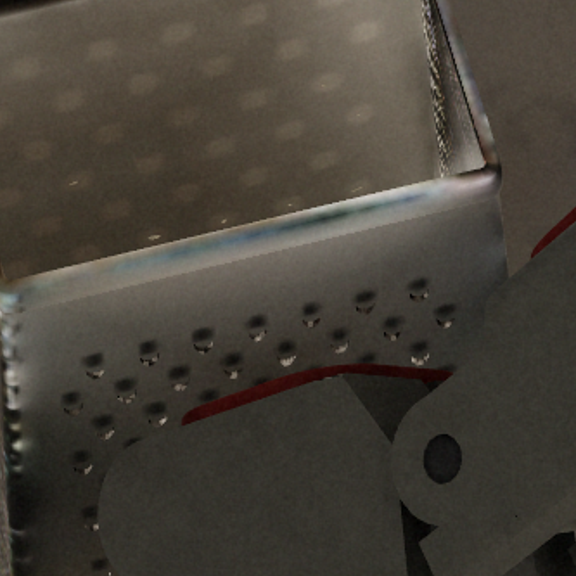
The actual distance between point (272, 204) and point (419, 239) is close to 9.9 cm.
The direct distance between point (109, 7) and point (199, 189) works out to 7.4 cm.
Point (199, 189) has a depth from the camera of 64.7 cm.
